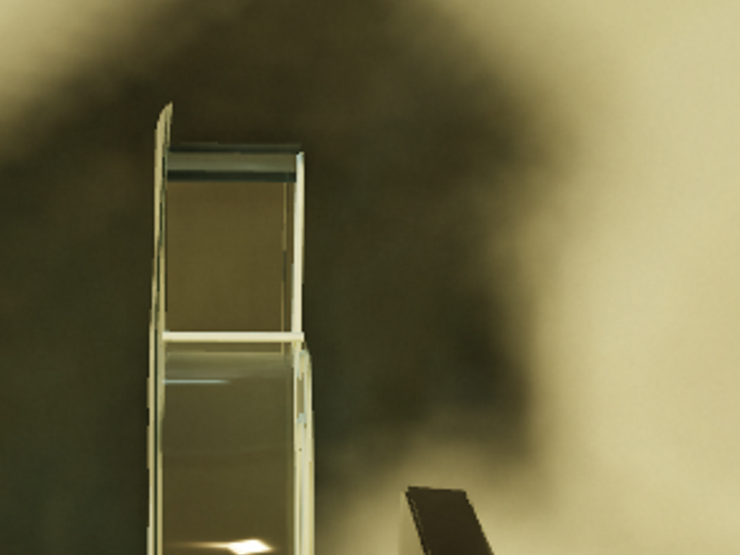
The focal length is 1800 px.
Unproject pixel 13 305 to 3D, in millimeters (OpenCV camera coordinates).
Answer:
(-64, 5, 319)

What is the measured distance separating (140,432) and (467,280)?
0.07 meters

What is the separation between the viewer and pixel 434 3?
0.34 meters

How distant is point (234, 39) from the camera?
33.8 cm

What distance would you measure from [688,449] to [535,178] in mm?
56

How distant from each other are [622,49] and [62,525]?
136 millimetres

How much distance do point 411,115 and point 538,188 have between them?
2.7cm

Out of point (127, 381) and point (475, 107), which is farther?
point (475, 107)

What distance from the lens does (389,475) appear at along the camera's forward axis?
1.033ft

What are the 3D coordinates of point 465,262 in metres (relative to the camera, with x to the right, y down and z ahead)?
(0.017, -0.003, 0.328)

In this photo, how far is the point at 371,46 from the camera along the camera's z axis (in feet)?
1.11

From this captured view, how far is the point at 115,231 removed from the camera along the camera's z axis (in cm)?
32.5

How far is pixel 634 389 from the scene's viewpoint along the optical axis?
1.060 feet

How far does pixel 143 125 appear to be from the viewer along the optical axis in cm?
33.1

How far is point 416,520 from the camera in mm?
170

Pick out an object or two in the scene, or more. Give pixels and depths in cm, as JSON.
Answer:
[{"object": "clear tape pack", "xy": [216, 257], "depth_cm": 31.3}]
